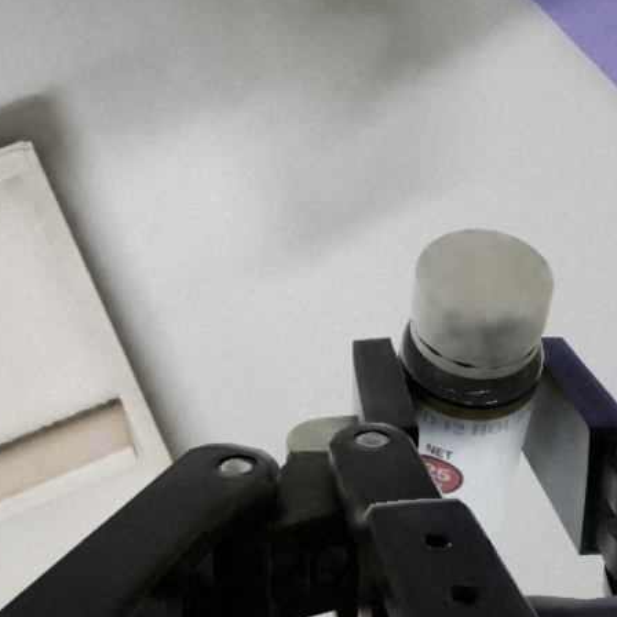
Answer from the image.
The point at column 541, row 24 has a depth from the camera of twenty-nine centimetres.
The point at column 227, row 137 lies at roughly twenty-seven centimetres from the camera.
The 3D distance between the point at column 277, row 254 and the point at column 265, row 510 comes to eighteen centimetres.
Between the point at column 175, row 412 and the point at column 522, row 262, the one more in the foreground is the point at column 522, row 262.
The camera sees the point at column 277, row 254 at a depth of twenty-nine centimetres.
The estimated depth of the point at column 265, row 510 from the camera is twelve centimetres.
